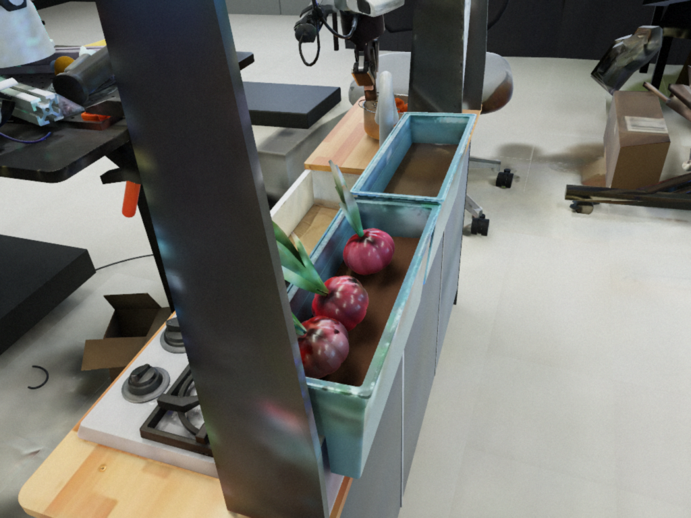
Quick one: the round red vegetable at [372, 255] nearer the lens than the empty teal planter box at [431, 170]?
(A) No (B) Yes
B

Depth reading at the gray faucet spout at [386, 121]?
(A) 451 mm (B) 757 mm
B

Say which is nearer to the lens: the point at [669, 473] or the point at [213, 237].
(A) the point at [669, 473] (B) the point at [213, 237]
B

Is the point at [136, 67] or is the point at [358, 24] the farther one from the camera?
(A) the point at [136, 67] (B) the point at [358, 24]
B

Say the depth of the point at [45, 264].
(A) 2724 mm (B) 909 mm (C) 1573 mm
C

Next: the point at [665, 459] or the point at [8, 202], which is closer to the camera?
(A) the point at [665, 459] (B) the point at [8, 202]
A

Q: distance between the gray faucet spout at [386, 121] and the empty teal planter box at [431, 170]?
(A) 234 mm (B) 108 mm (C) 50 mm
B

